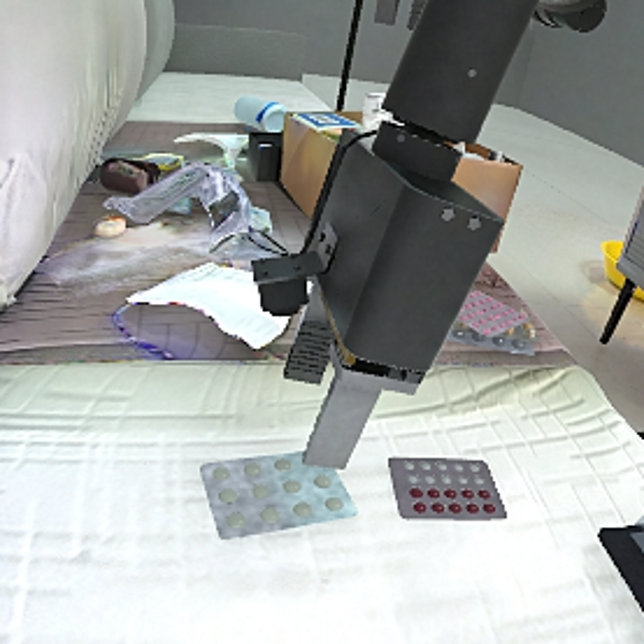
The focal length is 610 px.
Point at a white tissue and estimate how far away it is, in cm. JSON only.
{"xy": [238, 291], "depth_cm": 47.0}
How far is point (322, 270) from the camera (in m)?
0.28
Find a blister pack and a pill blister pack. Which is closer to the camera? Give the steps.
Blister pack: at (291, 501), depth ≈ 32.0 cm
Pill blister pack: at (449, 480), depth ≈ 35.6 cm
Depths: 32.0 < 35.6
Answer: blister pack
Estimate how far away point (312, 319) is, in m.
0.36
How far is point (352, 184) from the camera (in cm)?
28.1
